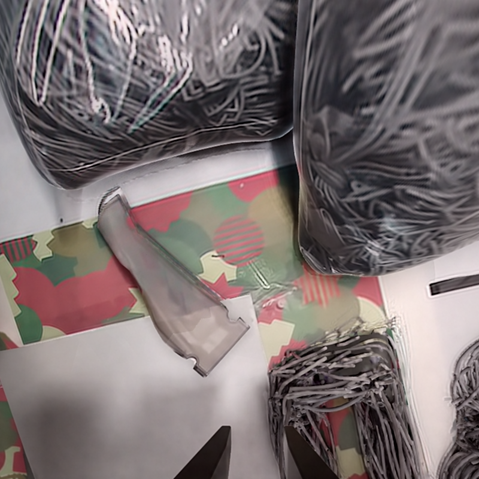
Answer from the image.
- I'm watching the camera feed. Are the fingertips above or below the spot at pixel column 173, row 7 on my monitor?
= below
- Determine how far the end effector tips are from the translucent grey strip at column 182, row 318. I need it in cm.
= 10
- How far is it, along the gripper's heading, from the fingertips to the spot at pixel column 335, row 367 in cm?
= 7
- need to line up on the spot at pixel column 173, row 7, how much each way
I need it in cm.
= 3 left / 18 up
